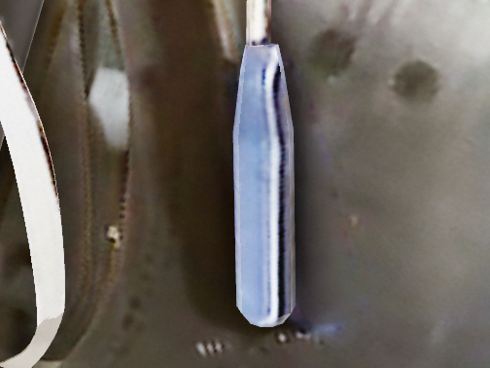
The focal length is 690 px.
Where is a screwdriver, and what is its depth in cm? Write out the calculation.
Location: (266, 137)
Endpoints: (235, 114), (290, 113)
Apparent span = √((290 - 235)² + (114 - 113)²) = 55 px
Physical span ≈ 1.2 cm
Depth = focal length · physical span / apparent span = 690 · 1.2 / 55 = 15.1 cm
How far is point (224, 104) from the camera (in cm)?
16.0
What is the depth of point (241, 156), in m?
0.149
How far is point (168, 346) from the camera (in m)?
0.174
